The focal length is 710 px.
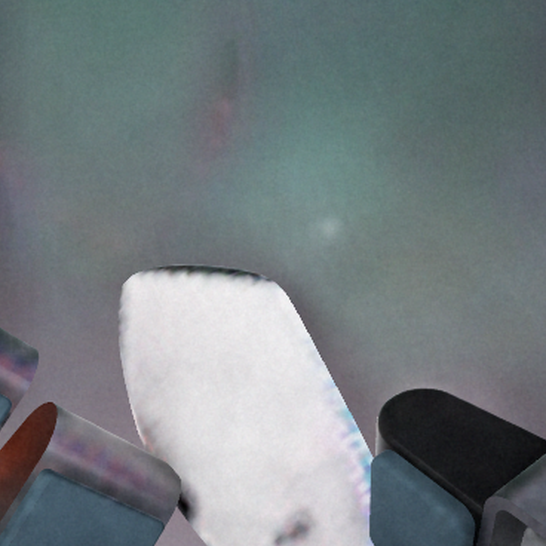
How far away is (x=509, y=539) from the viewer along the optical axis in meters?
0.093

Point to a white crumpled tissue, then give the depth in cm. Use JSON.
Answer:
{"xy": [224, 390], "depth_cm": 11.7}

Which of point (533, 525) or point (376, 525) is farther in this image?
point (376, 525)

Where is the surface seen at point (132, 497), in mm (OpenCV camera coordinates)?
(-22, 36, 110)

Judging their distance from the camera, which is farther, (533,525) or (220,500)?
(220,500)

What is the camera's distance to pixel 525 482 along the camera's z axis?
0.085 metres

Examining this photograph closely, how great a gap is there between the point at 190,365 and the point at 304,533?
35mm

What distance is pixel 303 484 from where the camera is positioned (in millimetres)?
116

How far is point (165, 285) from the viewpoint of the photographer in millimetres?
127

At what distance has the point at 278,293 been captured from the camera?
126 millimetres

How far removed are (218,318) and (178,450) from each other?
0.023 meters

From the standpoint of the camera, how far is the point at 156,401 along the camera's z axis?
0.125 m

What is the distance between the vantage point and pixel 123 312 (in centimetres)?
12.9

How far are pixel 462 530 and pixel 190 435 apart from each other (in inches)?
1.90

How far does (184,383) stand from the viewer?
0.122 metres

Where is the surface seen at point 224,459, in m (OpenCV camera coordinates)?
(-0.008, 0.030, 0.114)
